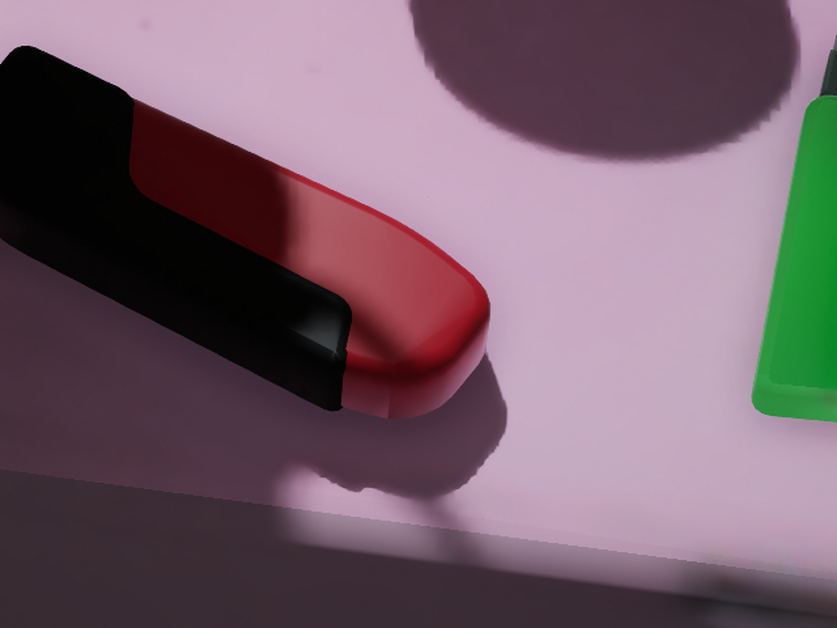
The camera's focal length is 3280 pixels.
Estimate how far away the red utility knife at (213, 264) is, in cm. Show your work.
Actual span ≈ 3.4 cm
Edges: (179, 334), (267, 159)
Apparent span = √((267 − 179)² + (334 − 159)²) = 196 px
Distance from the camera = focal length × actual span ÷ apparent span = 3280 × 3.4 ÷ 196 = 56.9 cm
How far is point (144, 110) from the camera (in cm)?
56.6
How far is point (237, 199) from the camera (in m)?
0.557
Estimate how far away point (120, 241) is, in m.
0.550
